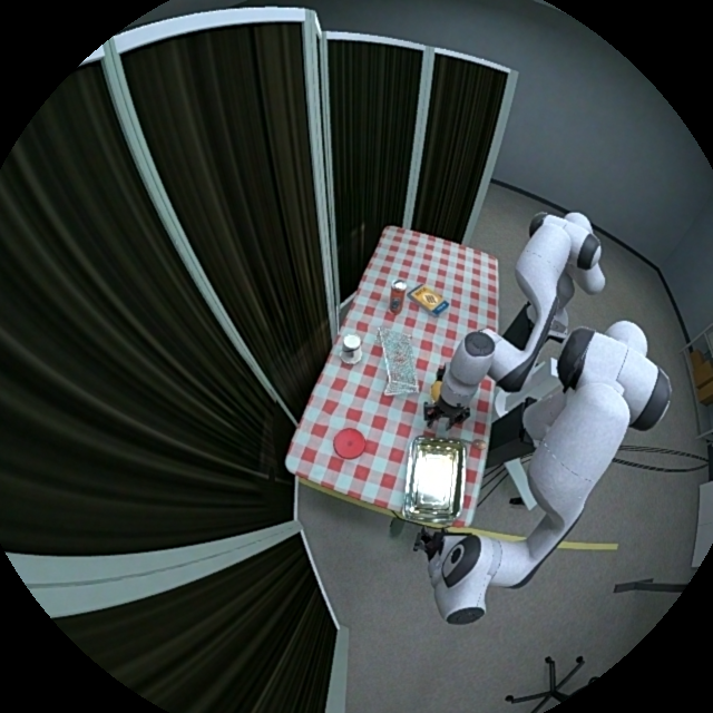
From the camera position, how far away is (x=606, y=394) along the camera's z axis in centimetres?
24.3

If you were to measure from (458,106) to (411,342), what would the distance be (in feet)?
5.032

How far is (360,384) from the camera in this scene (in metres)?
0.908

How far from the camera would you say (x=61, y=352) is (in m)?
0.175

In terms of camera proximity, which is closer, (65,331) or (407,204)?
(65,331)

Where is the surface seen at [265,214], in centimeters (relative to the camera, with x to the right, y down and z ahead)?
(-20.7, -32.3, 55.2)

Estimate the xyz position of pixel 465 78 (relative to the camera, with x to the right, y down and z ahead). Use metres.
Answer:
(0.635, -1.624, 0.942)

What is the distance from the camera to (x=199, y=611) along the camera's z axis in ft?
0.887

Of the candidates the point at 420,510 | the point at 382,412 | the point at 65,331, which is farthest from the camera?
the point at 382,412

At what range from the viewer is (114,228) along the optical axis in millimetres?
235

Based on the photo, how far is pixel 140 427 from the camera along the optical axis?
310 mm

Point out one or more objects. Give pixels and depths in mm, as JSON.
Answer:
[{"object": "silver metal tray", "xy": [446, 488], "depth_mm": 737}, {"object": "red round lid", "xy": [349, 446], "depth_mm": 795}]

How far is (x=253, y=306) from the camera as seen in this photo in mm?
695

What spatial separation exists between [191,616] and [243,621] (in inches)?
7.48

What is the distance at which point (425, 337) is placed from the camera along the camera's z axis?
3.288ft

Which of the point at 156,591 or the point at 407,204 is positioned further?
the point at 407,204

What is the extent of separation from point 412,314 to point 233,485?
33.44 inches

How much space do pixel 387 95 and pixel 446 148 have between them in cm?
65.3
